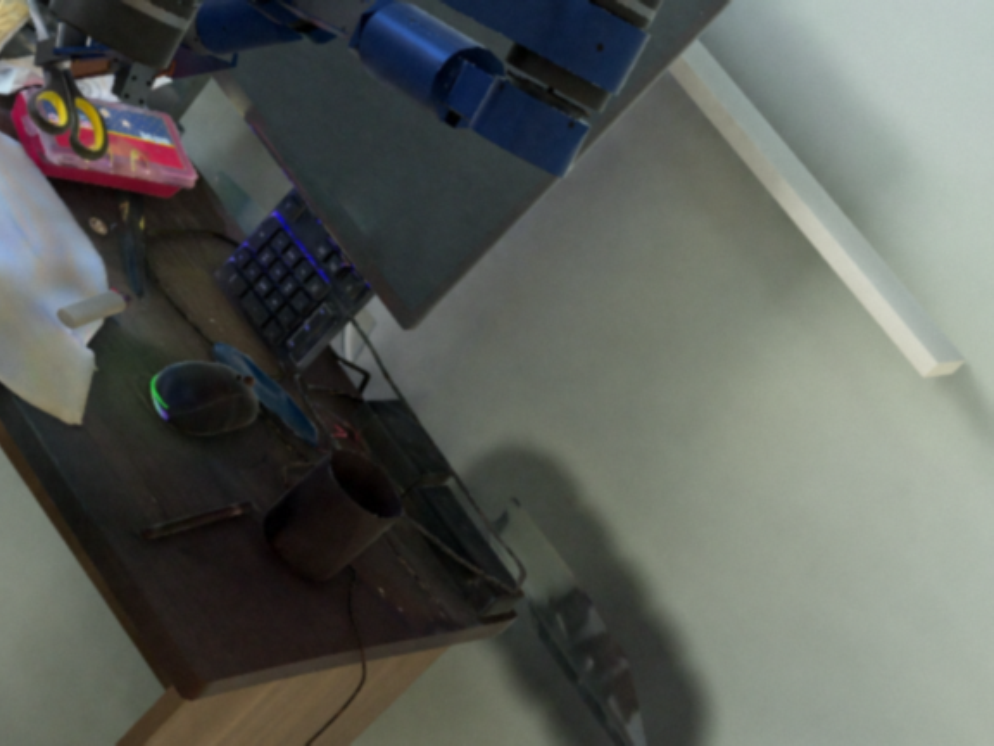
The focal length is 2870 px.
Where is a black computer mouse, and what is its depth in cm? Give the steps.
Pixel: (223, 391)
Edges: (205, 362), (205, 434)
Span in the image = 434 - 362 = 72 px
Physical span ≈ 6.2 cm
Distance = focal length * physical span / span in the image = 2870 * 6.2 / 72 = 247.1 cm
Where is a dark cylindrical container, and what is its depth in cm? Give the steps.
Pixel: (339, 520)
Edges: (281, 560), (381, 469)
Span in the image = sqrt((381 - 281)^2 + (560 - 469)^2) = 135 px
Physical span ≈ 11.3 cm
Distance = focal length * physical span / span in the image = 2870 * 11.3 / 135 = 240.2 cm
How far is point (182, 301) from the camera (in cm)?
257.1
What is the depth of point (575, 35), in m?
1.861
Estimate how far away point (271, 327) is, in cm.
259.1
